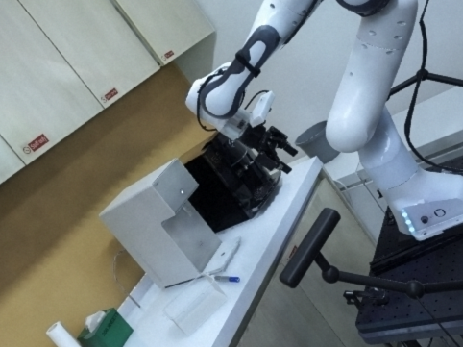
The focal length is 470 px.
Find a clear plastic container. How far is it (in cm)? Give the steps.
Pixel: (204, 296)
Edges: (174, 322), (216, 283)
Apparent span = sqrt((216 - 174)^2 + (322 - 283)^2) = 57 px
Physical span: about 16.5 cm
Depth = focal length * physical span / apparent span = 470 * 16.5 / 57 = 136.1 cm
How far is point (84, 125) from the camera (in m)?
2.009
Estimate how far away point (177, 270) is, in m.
1.680
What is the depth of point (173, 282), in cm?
173.0
